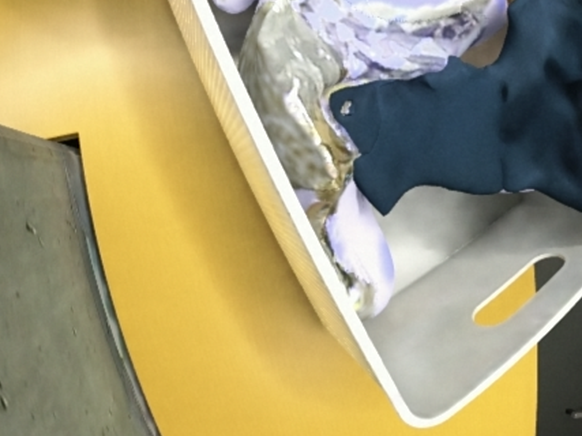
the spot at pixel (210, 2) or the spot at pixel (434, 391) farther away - the spot at pixel (210, 2)
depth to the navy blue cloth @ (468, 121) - 21.9 cm
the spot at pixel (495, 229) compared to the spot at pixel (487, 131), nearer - the spot at pixel (487, 131)
